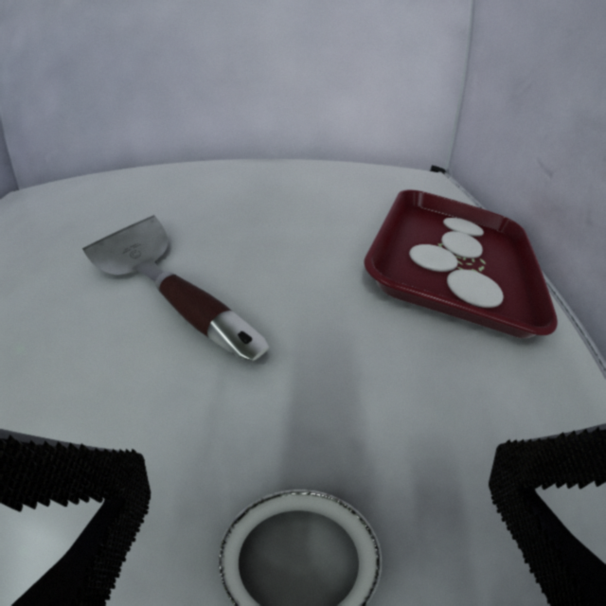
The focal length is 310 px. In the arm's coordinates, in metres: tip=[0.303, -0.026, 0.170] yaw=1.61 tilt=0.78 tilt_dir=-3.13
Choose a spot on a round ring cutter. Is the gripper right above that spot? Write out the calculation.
Round ring cutter: at (308, 499)
Where the gripper would land: (310, 530)
Offset right in the image ≈ -0.002 m
Offset up in the image ≈ 0.010 m
Image right, in the arm's axes = (cos(yaw), sin(yaw)) = (cos(1.61), sin(1.61)) = (-0.039, 0.999)
Image up, in the arm's axes = (-sin(yaw), cos(yaw)) = (-0.999, -0.039)
Move = offset right × image right + offset up × image up = -0.002 × (-0.039, 0.999) + 0.010 × (-0.999, -0.039) = (-0.010, -0.002) m
New position = tip + move = (0.303, -0.026) + (-0.010, -0.002) = (0.293, -0.028) m
Length of the move = √((-0.010)² + (-0.002)²) = 0.010 m
Lined up (within 0.02 m)? 0.010 < 0.02, so yes
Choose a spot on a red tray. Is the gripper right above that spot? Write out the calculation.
Red tray: at (512, 254)
Where the gripper would land: (310, 530)
Offset right in the image ≈ 0.252 m
Offset up in the image ≈ 0.258 m
Image right, in the arm's axes = (cos(yaw), sin(yaw)) = (cos(1.61), sin(1.61)) = (-0.039, 0.999)
Image up, in the arm's axes = (-sin(yaw), cos(yaw)) = (-0.999, -0.039)
Move = offset right × image right + offset up × image up = 0.252 × (-0.039, 0.999) + 0.258 × (-0.999, -0.039) = (-0.268, 0.242) m
New position = tip + move = (0.303, -0.026) + (-0.268, 0.242) = (0.035, 0.216) m
Length of the move = √((-0.268)² + 0.242²) = 0.361 m
Lined up (within 0.02 m)? 0.361 ≥ 0.02, so no
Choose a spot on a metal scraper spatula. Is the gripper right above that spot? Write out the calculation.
Metal scraper spatula: at (139, 237)
Where the gripper would land: (310, 530)
Offset right in the image ≈ -0.173 m
Offset up in the image ≈ 0.245 m
Image right, in the arm's axes = (cos(yaw), sin(yaw)) = (cos(1.61), sin(1.61)) = (-0.039, 0.999)
Image up, in the arm's axes = (-sin(yaw), cos(yaw)) = (-0.999, -0.039)
Move = offset right × image right + offset up × image up = -0.173 × (-0.039, 0.999) + 0.245 × (-0.999, -0.039) = (-0.238, -0.182) m
New position = tip + move = (0.303, -0.026) + (-0.238, -0.182) = (0.065, -0.208) m
Length of the move = √((-0.238)² + (-0.182)²) = 0.300 m
Lined up (within 0.02 m)? 0.300 ≥ 0.02, so no
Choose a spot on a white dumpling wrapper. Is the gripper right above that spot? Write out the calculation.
White dumpling wrapper: at (451, 241)
Where the gripper would land: (310, 530)
Offset right in the image ≈ 0.163 m
Offset up in the image ≈ 0.264 m
Image right, in the arm's axes = (cos(yaw), sin(yaw)) = (cos(1.61), sin(1.61)) = (-0.039, 0.999)
Image up, in the arm's axes = (-sin(yaw), cos(yaw)) = (-0.999, -0.039)
Move = offset right × image right + offset up × image up = 0.163 × (-0.039, 0.999) + 0.264 × (-0.999, -0.039) = (-0.270, 0.153) m
New position = tip + move = (0.303, -0.026) + (-0.270, 0.153) = (0.033, 0.127) m
Length of the move = √((-0.270)² + 0.153²) = 0.310 m
Lined up (within 0.02 m)? 0.310 ≥ 0.02, so no
